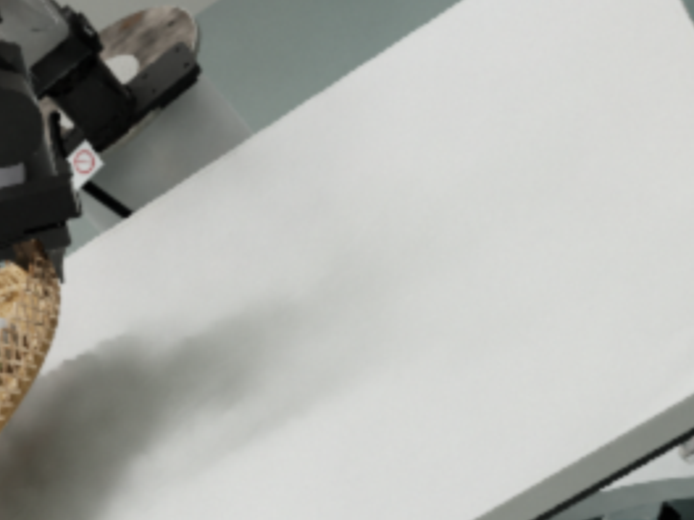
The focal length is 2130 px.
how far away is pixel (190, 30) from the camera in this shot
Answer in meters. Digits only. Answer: 2.10
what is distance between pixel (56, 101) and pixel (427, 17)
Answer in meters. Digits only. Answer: 1.51
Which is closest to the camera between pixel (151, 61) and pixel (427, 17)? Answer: pixel (151, 61)
